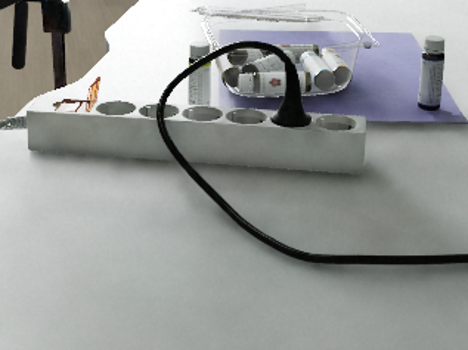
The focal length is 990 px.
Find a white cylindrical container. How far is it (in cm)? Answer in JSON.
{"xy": [431, 87], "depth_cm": 104.6}
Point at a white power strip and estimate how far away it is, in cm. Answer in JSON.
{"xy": [328, 152], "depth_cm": 90.7}
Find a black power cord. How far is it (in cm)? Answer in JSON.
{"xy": [390, 259], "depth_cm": 74.3}
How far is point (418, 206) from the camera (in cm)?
85.2
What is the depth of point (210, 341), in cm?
66.0
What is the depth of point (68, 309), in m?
0.696
